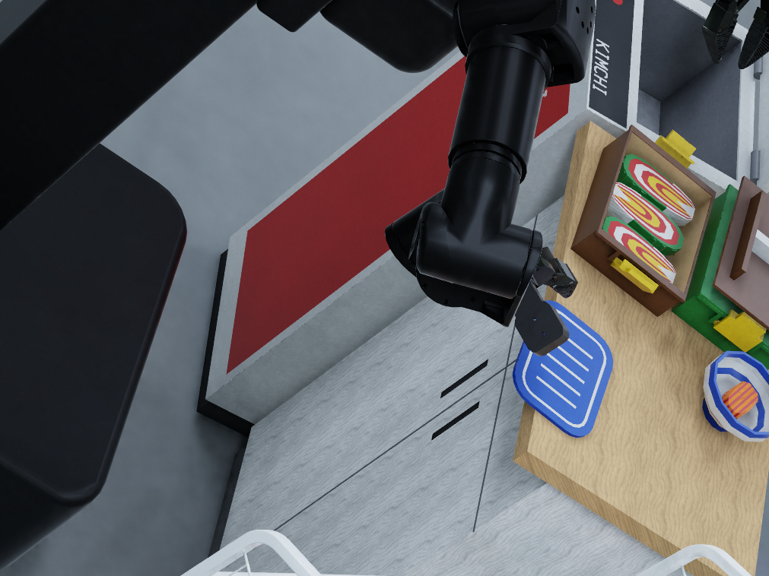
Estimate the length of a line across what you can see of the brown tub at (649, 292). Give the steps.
Physical size ≈ 16.2 cm
Edge pixels: (587, 198), (703, 235)
Apparent size = √((703 - 587)² + (235 - 198)²) = 122 px
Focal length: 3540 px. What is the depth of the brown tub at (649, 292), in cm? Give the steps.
Depth = focal length × physical size / apparent size = 3540 × 16.2 / 122 = 470.1 cm
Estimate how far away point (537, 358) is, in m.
4.29
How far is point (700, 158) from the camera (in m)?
4.83
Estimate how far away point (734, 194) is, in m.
4.60
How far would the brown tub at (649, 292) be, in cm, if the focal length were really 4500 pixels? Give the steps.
Depth = focal length × physical size / apparent size = 4500 × 16.2 / 122 = 597.5 cm
